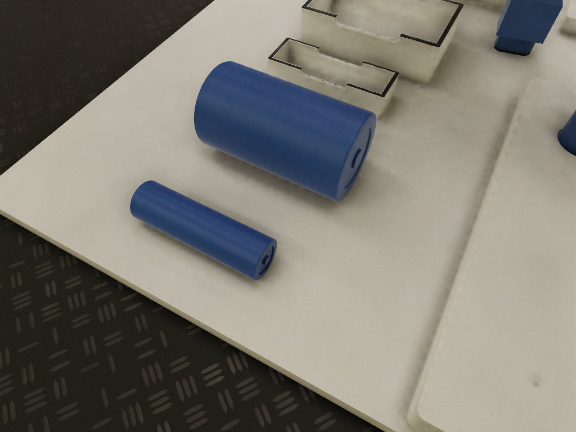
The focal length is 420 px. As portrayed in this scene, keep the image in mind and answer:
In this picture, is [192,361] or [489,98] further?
[489,98]

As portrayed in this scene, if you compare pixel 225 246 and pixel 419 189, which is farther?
pixel 419 189

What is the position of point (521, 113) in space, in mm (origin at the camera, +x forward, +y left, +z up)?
(165, -90, 40)

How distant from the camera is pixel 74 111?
7.72 inches

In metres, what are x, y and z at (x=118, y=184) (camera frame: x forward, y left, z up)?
(0.161, 0.064, 0.012)

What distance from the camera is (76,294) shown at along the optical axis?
0.144 m

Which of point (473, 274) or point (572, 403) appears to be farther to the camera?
point (473, 274)

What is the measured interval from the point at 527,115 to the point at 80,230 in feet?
0.564

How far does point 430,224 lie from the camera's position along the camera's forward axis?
0.495 feet

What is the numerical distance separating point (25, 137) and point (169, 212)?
97mm

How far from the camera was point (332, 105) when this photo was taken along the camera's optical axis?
139 millimetres

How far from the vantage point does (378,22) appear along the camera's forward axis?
216 millimetres

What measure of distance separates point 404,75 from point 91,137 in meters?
0.140

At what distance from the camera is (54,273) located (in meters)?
0.148

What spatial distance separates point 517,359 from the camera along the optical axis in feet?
0.363

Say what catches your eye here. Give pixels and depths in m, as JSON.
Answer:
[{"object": "thin blue rod", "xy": [221, 238], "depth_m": 0.131}, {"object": "large blue cylinder", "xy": [264, 115], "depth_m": 0.140}]

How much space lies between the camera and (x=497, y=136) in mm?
176

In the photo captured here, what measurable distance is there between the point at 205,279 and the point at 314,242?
39mm
